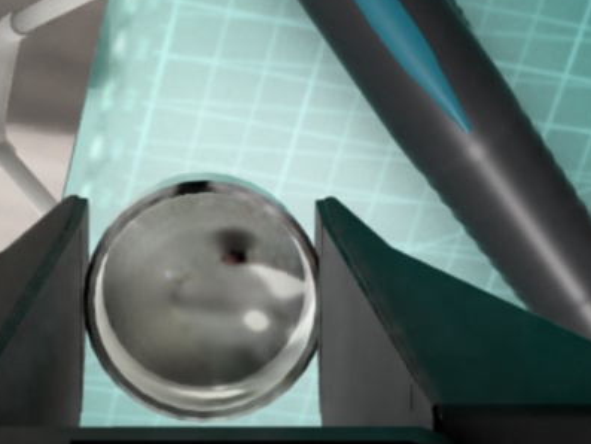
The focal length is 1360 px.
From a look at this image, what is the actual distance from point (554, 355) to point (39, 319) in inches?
2.08

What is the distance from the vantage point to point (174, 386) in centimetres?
18.3

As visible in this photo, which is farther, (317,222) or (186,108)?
(186,108)

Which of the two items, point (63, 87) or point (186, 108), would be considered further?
point (63, 87)

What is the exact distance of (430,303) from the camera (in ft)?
0.437

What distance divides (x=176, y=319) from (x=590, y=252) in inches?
3.76

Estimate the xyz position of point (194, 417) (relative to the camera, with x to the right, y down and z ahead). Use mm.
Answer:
(-13, 25, 173)

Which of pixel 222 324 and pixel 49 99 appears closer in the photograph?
pixel 222 324

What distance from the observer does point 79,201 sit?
176 millimetres

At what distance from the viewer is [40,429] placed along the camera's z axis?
0.335 feet

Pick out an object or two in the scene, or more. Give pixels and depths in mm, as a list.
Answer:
- small round container [209, 315]: 185 mm

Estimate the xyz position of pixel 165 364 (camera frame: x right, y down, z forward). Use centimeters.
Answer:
(-1.8, 1.9, 18.5)

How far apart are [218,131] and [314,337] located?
0.301ft

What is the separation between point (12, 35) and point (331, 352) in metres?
0.315

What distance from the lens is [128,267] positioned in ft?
0.602

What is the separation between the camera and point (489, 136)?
23.8 centimetres

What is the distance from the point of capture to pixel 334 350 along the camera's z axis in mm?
160

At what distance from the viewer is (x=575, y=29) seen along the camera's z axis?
265mm
